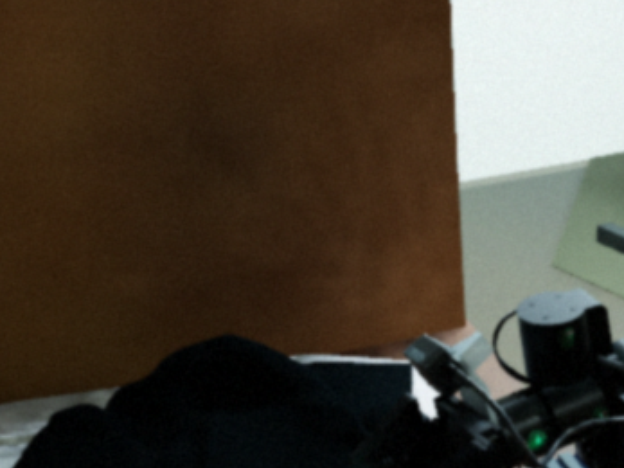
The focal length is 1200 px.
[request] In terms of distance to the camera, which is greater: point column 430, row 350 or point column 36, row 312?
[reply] point column 36, row 312
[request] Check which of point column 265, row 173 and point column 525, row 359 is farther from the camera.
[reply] point column 265, row 173
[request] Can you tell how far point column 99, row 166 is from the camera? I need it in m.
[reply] 1.43
